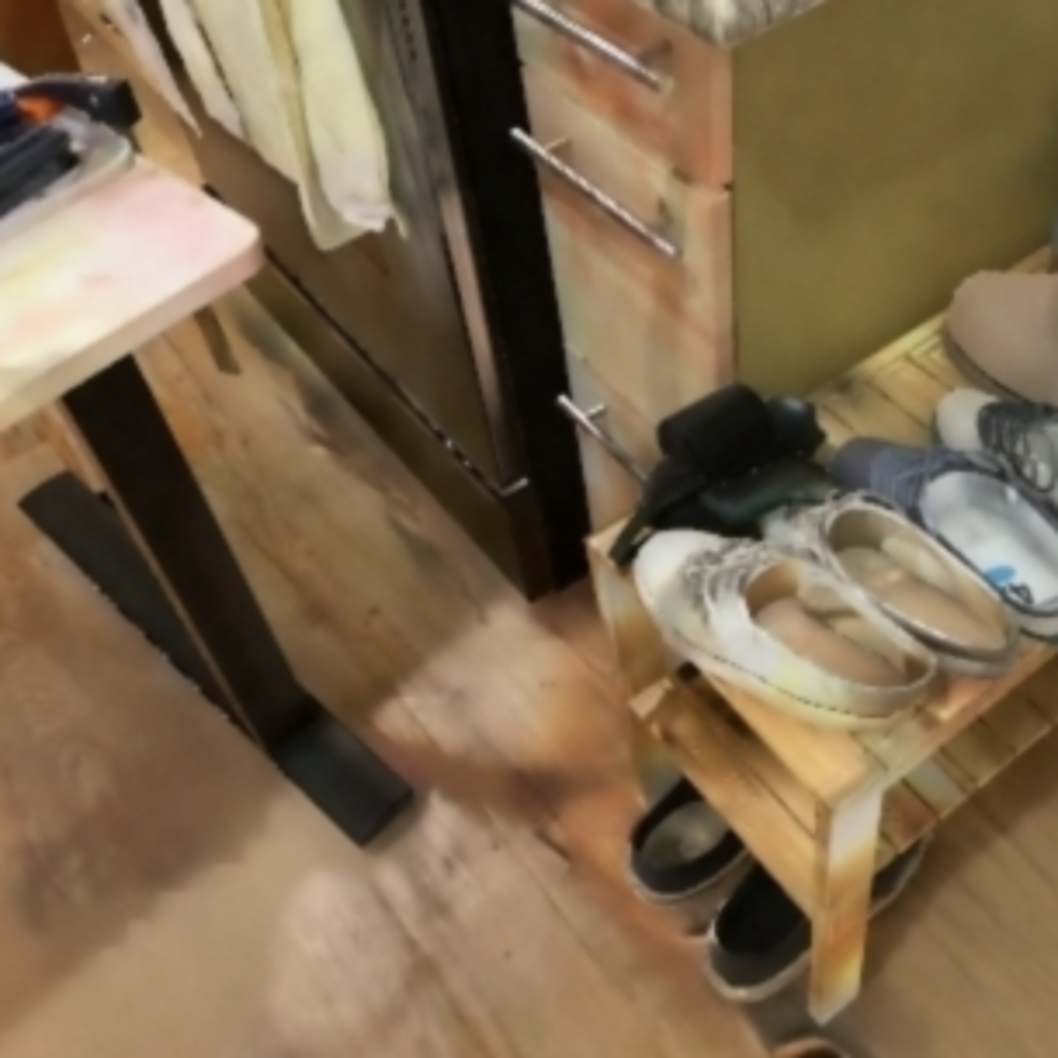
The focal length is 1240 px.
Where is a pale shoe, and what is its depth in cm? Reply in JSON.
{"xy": [775, 657], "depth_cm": 81.3}
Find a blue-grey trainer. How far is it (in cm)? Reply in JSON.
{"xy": [983, 504], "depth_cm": 90.9}
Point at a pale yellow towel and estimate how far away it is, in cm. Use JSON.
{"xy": [289, 109], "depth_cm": 99.0}
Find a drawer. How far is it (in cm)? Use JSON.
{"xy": [626, 289], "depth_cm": 100.1}
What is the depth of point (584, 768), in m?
1.319
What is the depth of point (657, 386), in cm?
104.7
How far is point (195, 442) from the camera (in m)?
1.694
